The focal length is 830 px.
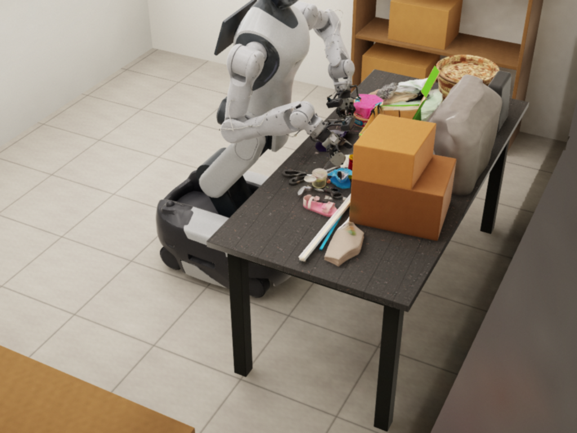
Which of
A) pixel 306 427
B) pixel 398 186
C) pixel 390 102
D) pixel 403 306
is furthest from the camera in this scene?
pixel 390 102

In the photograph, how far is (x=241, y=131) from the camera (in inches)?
130.72

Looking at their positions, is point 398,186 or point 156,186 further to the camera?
point 156,186

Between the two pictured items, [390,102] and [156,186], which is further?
[156,186]

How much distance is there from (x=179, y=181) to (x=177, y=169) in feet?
0.429

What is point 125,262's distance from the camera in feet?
13.771

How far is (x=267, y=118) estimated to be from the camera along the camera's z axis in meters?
3.245

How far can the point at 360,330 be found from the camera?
3790mm

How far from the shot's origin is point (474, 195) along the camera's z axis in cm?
336.4

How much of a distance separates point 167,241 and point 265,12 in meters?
1.252

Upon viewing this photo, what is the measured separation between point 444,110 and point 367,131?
0.422 meters

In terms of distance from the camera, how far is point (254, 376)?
3.560m

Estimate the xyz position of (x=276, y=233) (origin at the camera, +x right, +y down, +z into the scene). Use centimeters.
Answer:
(-4.6, 6.6, 315.7)

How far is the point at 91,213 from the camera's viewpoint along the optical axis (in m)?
4.547

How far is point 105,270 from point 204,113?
65.78 inches

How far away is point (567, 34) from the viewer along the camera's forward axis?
4.797 meters

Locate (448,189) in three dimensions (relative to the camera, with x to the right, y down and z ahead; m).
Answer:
(0.609, -0.102, 3.141)
